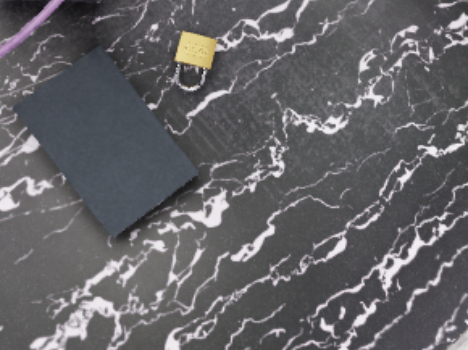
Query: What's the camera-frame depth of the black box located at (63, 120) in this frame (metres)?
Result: 1.23
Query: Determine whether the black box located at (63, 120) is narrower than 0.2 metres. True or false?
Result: True.
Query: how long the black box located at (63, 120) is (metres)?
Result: 0.16
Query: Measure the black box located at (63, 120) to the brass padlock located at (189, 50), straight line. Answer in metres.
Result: 0.14
